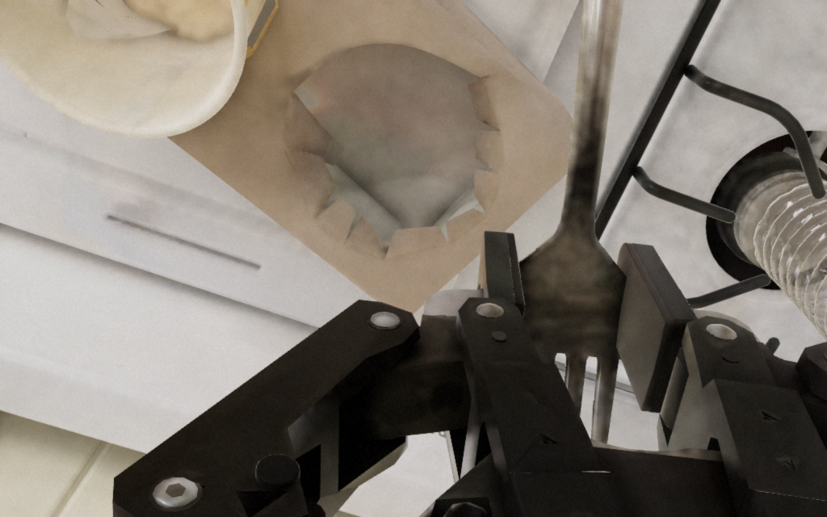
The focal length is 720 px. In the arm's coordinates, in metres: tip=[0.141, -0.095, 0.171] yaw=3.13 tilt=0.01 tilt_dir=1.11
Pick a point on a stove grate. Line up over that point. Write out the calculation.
Stove grate: at (805, 156)
Where the gripper would land: (524, 141)
Offset right in the picture: about 0.150 m
Offset up in the picture: about -0.021 m
Picture right, in the arm's axes = (cos(yaw), sin(yaw)) = (cos(3.13), sin(3.13)) = (-1.000, 0.012)
Picture up, in the arm's axes = (-sin(yaw), cos(yaw)) = (-0.012, -1.000)
Move = offset right * picture right + offset up * picture up = 0.150 * (-1.000, 0.012) + (-0.021) * (-0.012, -1.000) = (-0.150, 0.023) m
Goal = tip + move = (0.141, -0.095) + (-0.150, 0.023) = (-0.009, -0.072) m
Distance to move = sqrt((-0.150)^2 + 0.023^2) = 0.152 m
Lined up before moving (within 0.02 m)? 0.152 >= 0.02, so no
